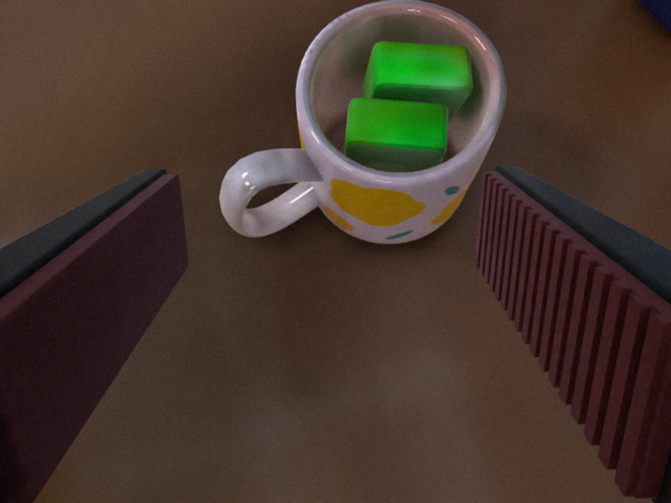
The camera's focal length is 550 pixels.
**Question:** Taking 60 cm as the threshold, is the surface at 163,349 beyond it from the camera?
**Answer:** no

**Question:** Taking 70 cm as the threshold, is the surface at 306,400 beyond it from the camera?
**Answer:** no

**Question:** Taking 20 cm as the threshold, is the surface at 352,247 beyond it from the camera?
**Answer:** yes

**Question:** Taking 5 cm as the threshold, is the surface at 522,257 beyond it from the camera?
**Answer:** yes

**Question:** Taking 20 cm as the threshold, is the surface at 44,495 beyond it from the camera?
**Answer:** yes

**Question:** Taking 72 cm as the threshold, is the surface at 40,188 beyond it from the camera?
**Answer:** no

